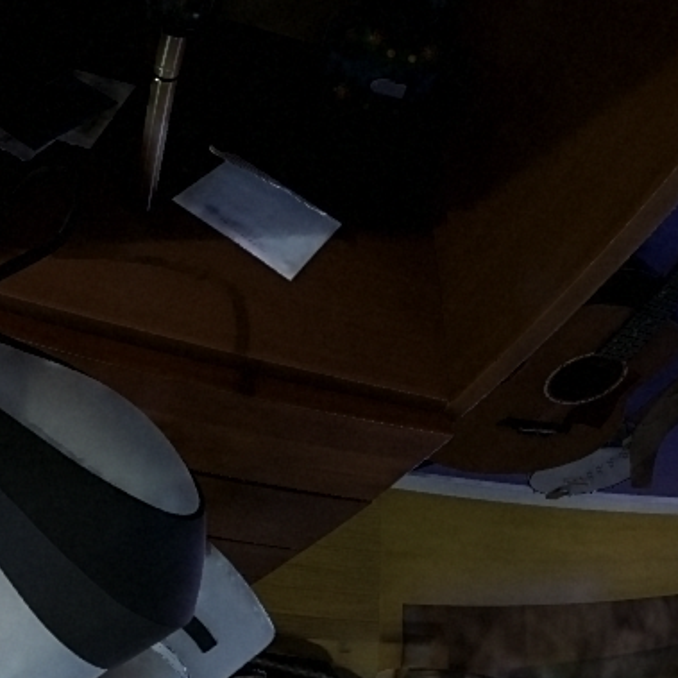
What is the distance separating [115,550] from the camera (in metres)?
0.120

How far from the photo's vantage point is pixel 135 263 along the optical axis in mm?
309

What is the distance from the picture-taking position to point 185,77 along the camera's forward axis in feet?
1.385

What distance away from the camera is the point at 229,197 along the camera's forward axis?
0.361 meters

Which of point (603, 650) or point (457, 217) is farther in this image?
point (603, 650)

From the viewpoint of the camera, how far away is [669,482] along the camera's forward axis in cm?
162.7

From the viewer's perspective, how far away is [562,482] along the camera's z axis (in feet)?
4.176

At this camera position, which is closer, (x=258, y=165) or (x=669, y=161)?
(x=669, y=161)

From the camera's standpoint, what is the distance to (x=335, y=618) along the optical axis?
4.234ft

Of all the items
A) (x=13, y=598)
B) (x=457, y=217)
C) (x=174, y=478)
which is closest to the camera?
(x=13, y=598)

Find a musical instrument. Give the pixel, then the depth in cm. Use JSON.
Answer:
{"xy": [635, 444], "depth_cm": 98.0}

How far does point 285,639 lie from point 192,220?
117.6 centimetres

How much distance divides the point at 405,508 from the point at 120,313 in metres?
1.356

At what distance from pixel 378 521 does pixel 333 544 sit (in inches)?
5.71

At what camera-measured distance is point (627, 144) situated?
0.220m

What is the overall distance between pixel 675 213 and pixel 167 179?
71.4 cm

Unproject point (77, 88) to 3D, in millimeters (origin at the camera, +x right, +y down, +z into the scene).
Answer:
(-191, -181, 361)

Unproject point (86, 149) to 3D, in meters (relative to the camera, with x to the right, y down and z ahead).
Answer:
(-0.168, -0.125, 0.342)
